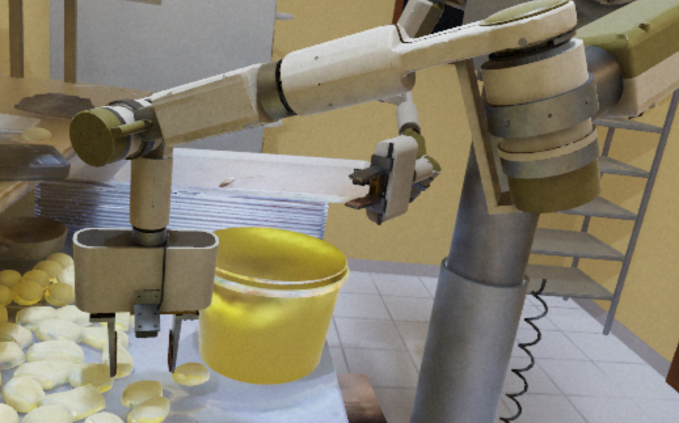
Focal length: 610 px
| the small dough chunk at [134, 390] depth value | 0.72 meters |
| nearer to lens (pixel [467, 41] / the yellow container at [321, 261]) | pixel [467, 41] |
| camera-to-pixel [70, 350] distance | 0.78 meters |
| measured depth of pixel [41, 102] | 1.20 meters |
